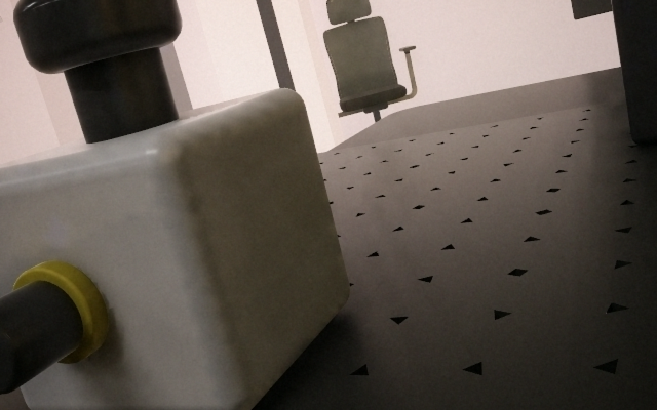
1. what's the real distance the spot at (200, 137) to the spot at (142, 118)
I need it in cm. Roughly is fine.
3 cm
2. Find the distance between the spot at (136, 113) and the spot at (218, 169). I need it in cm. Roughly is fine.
3 cm
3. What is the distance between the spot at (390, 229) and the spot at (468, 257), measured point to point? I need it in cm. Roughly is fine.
6 cm
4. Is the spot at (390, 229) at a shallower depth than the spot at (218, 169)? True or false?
false
